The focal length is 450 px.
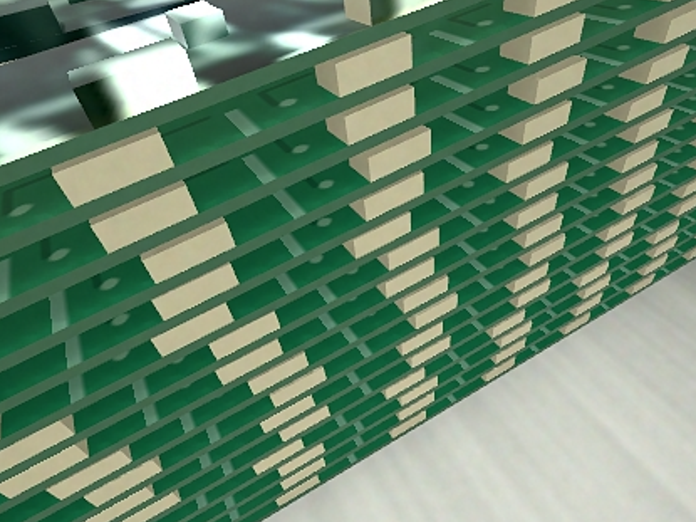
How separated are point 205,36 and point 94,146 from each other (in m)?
0.02

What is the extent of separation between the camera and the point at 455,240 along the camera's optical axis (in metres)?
0.06

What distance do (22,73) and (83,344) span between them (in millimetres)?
28

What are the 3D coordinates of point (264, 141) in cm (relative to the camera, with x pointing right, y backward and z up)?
(-0.7, -4.1, 1.0)

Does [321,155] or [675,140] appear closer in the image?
[321,155]

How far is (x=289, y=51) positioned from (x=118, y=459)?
4.6 cm

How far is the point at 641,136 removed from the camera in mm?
66

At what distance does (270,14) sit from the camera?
50 mm

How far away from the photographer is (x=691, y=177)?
3.18 inches

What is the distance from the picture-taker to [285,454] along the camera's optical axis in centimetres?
6.7

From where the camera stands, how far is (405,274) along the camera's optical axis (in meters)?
0.06

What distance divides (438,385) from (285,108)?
54mm

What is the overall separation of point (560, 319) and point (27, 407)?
0.285ft

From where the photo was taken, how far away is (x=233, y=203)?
0.04 m

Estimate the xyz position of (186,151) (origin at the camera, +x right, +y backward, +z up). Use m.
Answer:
(-0.013, -0.040, 0.009)

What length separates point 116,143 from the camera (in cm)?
3.7

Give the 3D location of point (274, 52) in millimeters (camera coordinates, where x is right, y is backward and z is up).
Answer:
(-5, -40, 16)

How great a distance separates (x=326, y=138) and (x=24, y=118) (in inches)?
0.93

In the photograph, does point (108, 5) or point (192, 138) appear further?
point (108, 5)

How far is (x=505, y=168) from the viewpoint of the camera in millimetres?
57

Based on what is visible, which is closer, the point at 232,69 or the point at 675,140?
the point at 232,69
